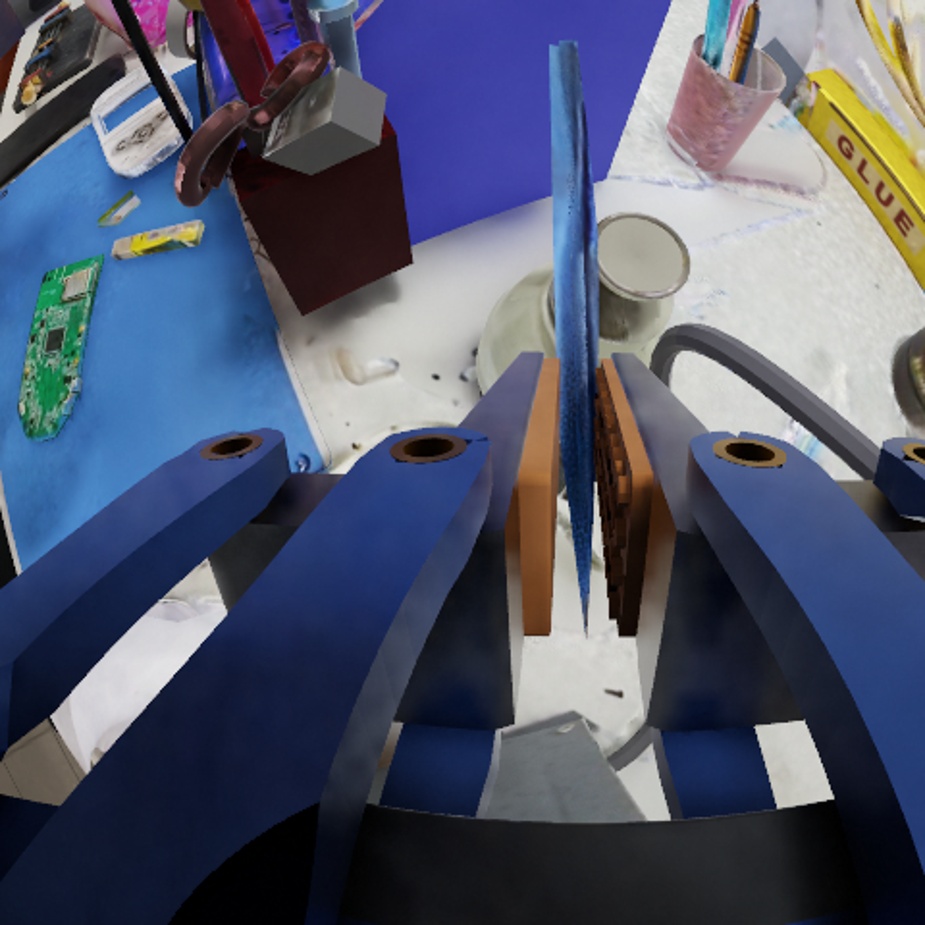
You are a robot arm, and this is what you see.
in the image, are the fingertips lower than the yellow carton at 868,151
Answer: yes
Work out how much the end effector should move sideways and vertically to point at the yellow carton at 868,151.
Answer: right: 20.5 cm, then up: 12.0 cm
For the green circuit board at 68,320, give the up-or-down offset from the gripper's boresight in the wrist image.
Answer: up: 2.2 cm
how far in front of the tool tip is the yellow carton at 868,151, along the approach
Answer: 24.8 cm
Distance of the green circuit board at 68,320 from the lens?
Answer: 21.4 cm
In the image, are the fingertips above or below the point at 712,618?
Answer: above
